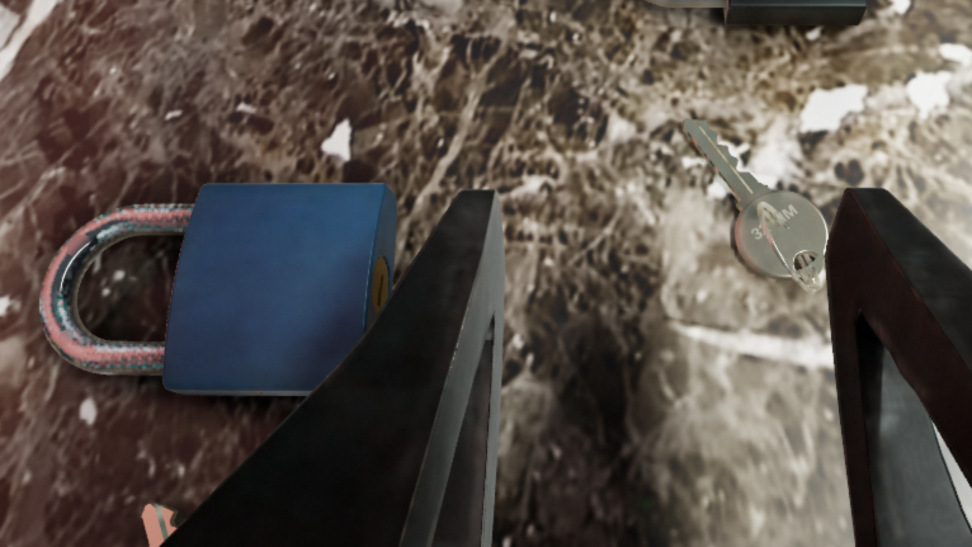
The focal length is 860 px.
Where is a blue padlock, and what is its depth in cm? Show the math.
Position in the image: (274, 291)
Opposite edges: (218, 184), (218, 395)
Size in the image = 395 - 184 = 211 px
True size ≈ 3.8 cm
Distance = focal length * true size / size in the image = 860 * 3.8 / 211 = 15.5 cm
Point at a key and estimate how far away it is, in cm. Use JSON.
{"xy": [764, 226], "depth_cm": 14.8}
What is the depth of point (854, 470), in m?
0.097
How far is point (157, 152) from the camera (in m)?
0.175
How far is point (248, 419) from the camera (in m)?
0.154
